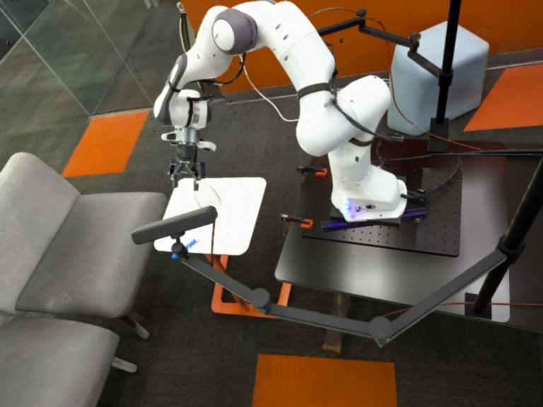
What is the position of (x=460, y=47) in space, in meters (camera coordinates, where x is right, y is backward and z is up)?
(1.005, -1.999, 0.828)

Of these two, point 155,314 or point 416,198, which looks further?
point 155,314

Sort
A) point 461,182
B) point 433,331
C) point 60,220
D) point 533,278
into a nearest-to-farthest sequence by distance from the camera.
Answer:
point 533,278 → point 461,182 → point 433,331 → point 60,220

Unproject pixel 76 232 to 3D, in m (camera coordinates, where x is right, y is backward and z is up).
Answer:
(-0.994, -1.912, -0.146)

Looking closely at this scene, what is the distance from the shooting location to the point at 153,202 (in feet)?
6.252

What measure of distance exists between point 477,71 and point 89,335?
2.322 meters

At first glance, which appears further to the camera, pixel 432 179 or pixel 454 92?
pixel 454 92

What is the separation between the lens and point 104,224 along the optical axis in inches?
73.73

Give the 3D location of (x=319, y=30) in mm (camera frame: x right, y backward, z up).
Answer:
(178, -1384, 639)

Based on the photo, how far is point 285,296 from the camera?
188.3 centimetres

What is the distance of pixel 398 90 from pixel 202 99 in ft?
4.272

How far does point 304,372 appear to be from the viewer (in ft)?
5.465

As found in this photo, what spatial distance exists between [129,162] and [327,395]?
2.121 meters

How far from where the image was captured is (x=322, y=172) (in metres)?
1.297

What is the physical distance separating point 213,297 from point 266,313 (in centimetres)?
135.0

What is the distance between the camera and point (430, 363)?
5.122 ft

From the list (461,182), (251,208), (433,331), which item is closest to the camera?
(461,182)

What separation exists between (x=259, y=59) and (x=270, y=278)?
1.517 meters

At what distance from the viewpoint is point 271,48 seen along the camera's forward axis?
88.8cm

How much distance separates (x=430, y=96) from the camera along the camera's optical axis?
2060 millimetres

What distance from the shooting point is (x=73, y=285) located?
5.567 feet

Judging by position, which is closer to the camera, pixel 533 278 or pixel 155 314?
pixel 533 278

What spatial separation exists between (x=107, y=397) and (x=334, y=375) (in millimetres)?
1105
